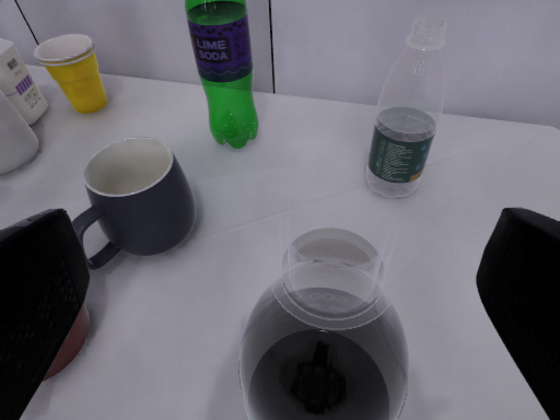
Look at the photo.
(1) What's the extra depth of the yellow cup at 69,45 beyond the clear water bottle at 401,115? [m] Roughly is fine. Return JSON.
Solution: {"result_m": 0.20}
(2) How much distance separates the camera from the green soda bottle at 236,111? [m] Roughly is fine. Return JSON.
Solution: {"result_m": 0.44}
(3) How far back is the surface at 7,73 relative to the dark blue mug at 131,212, as seen by the camera? [m] Roughly is fine. Return JSON.
Solution: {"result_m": 0.17}
(4) what is distance of the surface at 206,69 to the camera
[m] Roughly is fine. Return JSON.
Solution: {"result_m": 0.40}
(5) What's the depth to the surface at 434,9? [m] Roughly is fine. Return JSON.
Solution: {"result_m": 0.43}
(6) So how far away from us is the surface at 126,185 in this picture? [m] Roughly is fine. Return JSON.
Solution: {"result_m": 0.40}
(7) What's the z-distance of the surface at 485,22 from the camera? [m] Roughly is fine. Return JSON.
Solution: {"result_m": 0.43}
(8) Could you check which is nearer to the camera, the surface at 543,62 or the surface at 23,308? Return JSON.
Solution: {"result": "surface at 23,308"}
